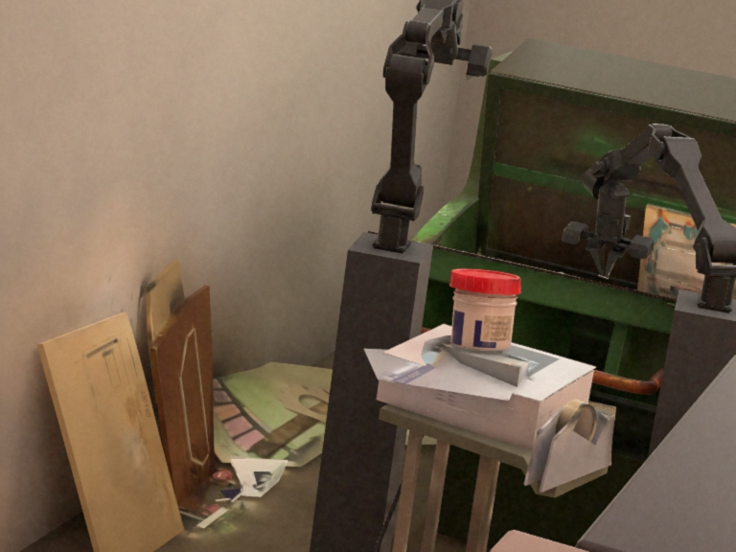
Input: What's the distance from my viewpoint to the grey tape dispenser at 558,450? Answer in a sentence.
Output: In camera coordinates, the grey tape dispenser at 558,450 has a depth of 301 cm.
Input: How far off is the tape roll at 569,407 from whoever took this picture? Answer in a sentence.
Output: The camera is separated from the tape roll at 569,407 by 305 cm.
Input: What's the 3D distance the tape roll at 569,407 to the red lid white plastic jar at 483,318? Answer in a sentence.
Output: Taking depth into account, the tape roll at 569,407 and the red lid white plastic jar at 483,318 are 30 cm apart.
Input: is the camera less than 200 cm away from the red lid white plastic jar at 483,318
True or false?
Output: false
